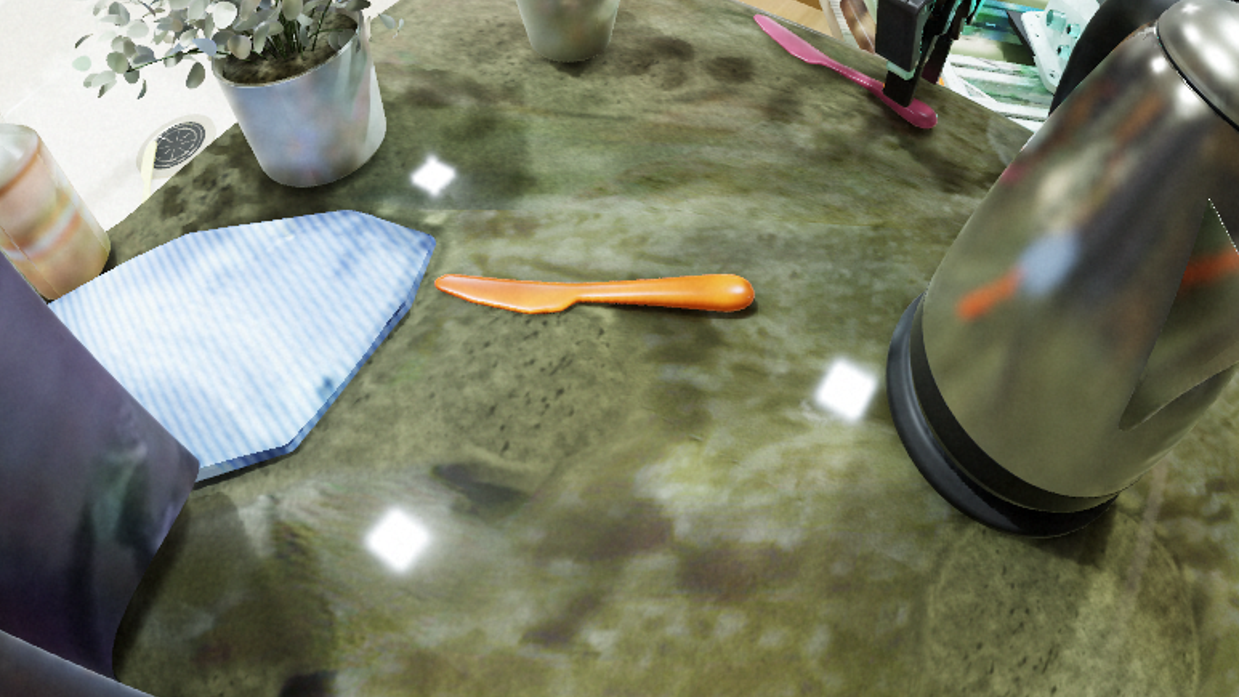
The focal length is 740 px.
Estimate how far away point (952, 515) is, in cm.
32.1
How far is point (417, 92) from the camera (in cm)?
50.4
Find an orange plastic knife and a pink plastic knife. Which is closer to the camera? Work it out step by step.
Orange plastic knife: at (565, 295), depth ≈ 39.5 cm
Pink plastic knife: at (803, 52), depth ≈ 51.0 cm
Compare the depths: 39.5 < 51.0
Closer: orange plastic knife
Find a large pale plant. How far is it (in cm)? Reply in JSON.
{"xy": [339, 124], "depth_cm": 42.3}
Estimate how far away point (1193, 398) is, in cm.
21.2
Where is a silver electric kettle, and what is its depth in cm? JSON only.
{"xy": [1034, 311], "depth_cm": 24.0}
